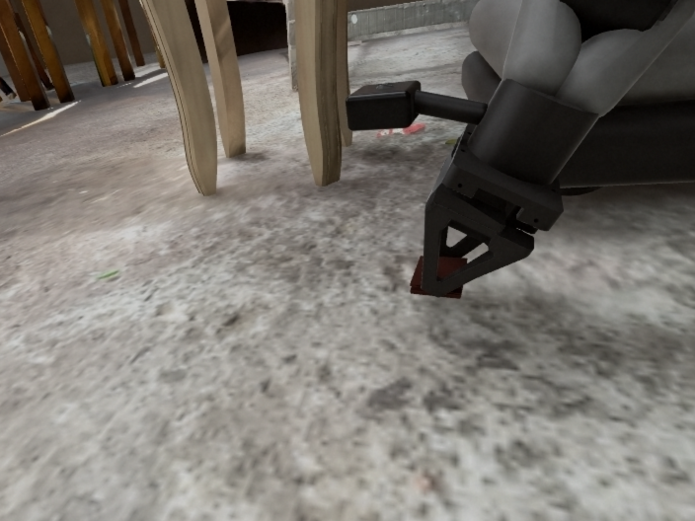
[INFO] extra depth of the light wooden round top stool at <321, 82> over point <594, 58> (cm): 30
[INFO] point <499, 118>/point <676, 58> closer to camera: point <499, 118>
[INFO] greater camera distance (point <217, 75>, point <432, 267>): point <217, 75>
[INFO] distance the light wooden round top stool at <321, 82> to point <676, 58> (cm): 34
